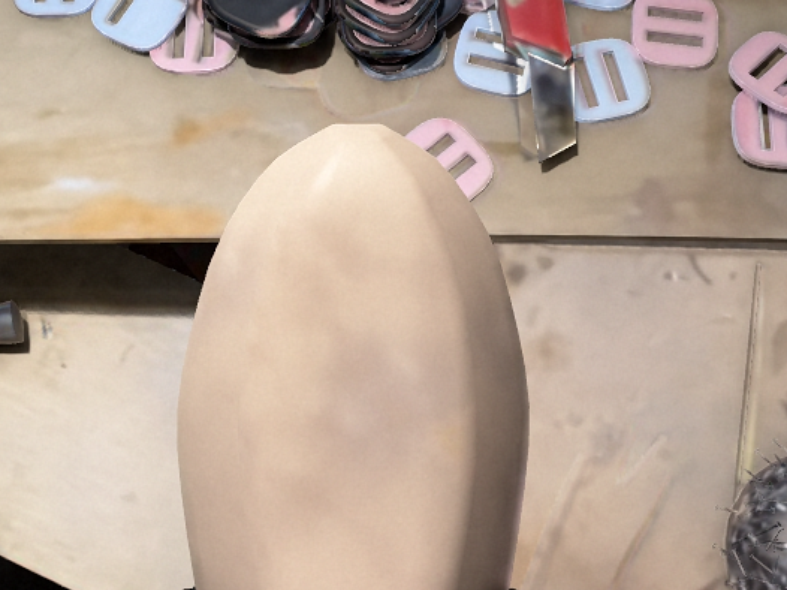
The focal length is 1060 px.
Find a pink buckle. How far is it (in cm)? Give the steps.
Position in the image: (688, 60)
Endpoints: (631, 35), (717, 35)
Apparent span = 717 - 631 = 86 px
Physical span: about 4.2 cm
Depth = focal length * physical span / apparent span = 1060 * 4.2 / 86 = 51.8 cm
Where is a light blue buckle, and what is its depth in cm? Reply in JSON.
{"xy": [476, 80], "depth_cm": 49.9}
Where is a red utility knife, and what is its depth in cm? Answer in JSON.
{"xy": [548, 27], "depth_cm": 49.1}
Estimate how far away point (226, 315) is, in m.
0.17
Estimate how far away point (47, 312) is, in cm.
55.7
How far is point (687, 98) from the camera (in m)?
0.50
